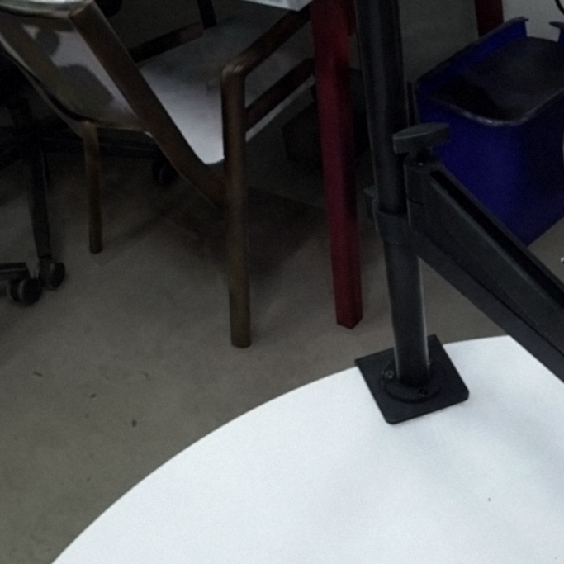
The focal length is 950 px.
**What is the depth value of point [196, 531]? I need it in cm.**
about 73.0 centimetres

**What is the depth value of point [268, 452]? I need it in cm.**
about 77.9 centimetres

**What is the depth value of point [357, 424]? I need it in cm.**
about 78.6 centimetres

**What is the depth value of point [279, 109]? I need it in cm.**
about 183.3 centimetres

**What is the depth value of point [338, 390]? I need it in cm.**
about 82.0 centimetres

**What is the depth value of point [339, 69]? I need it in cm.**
about 161.4 centimetres

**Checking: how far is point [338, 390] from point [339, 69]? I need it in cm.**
about 91.2 centimetres

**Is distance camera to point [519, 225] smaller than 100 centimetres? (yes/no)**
no

